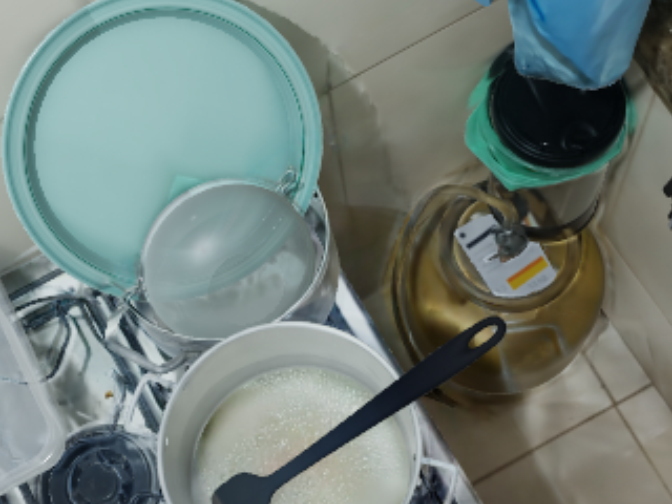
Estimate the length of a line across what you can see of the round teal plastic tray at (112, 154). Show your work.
True span ≈ 34.3 cm
Opposite edges: (8, 197), (301, 60)
Span in pixels = sqrt((301 - 8)^2 + (197 - 60)^2) = 323 px
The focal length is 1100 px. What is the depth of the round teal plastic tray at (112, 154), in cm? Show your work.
Depth = focal length * true span / span in pixels = 1100 * 34.3 / 323 = 116.8 cm
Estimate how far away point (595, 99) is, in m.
1.64
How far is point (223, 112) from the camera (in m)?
1.20
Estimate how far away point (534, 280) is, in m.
1.91
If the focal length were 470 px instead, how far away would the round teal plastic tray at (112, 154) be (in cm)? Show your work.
Depth = focal length * true span / span in pixels = 470 * 34.3 / 323 = 49.9 cm
